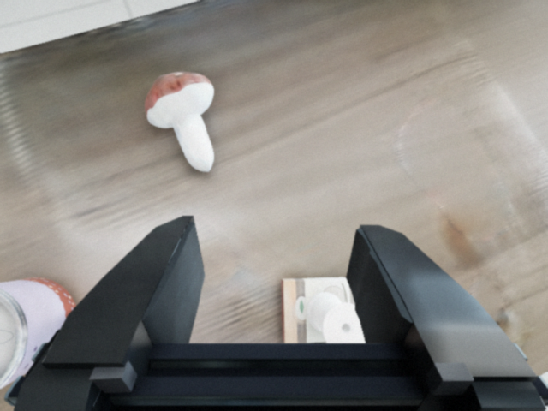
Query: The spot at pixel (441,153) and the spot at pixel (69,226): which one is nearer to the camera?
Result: The spot at pixel (69,226)
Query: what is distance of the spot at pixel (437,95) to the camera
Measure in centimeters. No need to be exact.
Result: 28 cm
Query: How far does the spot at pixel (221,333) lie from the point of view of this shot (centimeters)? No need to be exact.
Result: 22 cm
